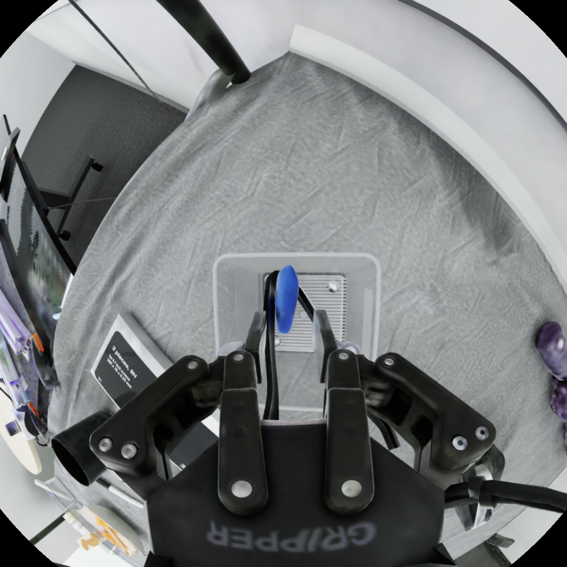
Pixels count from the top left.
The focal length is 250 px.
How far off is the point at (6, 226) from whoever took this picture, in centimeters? About 33.0 centimeters
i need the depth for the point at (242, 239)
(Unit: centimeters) About 23.2 centimeters
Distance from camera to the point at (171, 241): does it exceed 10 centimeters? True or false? True
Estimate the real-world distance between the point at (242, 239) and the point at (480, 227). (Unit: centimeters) About 24.3 centimeters
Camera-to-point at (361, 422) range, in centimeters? About 6.2 centimeters
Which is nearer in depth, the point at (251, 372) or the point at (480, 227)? The point at (251, 372)
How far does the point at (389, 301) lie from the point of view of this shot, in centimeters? About 21.5 centimeters
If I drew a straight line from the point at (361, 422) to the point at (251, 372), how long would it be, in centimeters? About 4.4 centimeters
